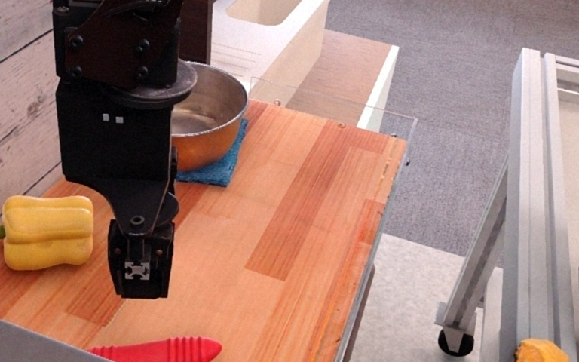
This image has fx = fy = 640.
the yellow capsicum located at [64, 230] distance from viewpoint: 41.2 centimeters
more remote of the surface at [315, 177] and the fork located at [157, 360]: the surface at [315, 177]
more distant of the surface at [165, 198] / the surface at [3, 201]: the surface at [3, 201]
